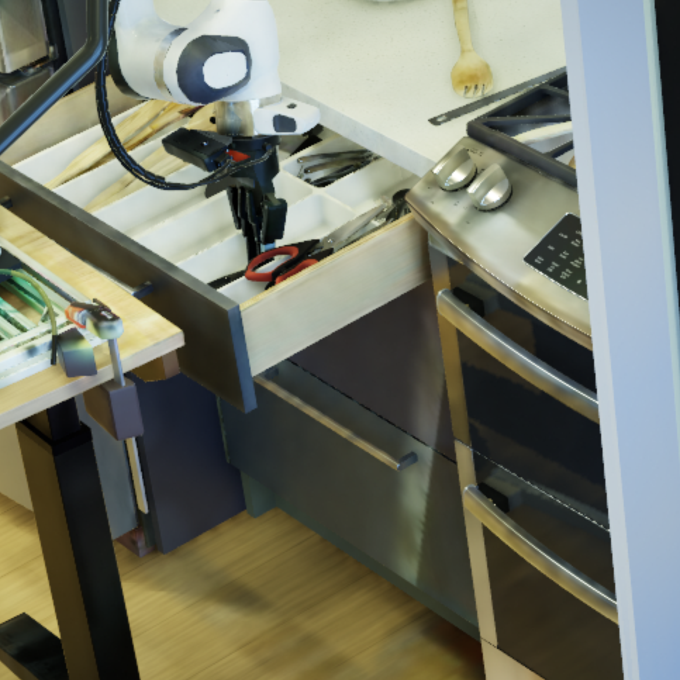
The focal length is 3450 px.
Seen from the camera, the wooden utensil near [473, 75] lies at a depth of 4.51 m.
The distance between the lens and the spot at pixel [555, 472] is 4.37 m.
Between the spot at pixel [324, 569] and the spot at pixel [486, 340], the one lying at greater depth is the spot at pixel [324, 569].
distance from the wooden utensil near [473, 75] to the spot at pixel [209, 531] is roughly 1.08 m
A string stretched from the spot at pixel [486, 340] to the spot at pixel [442, 446] would measure 0.47 m.
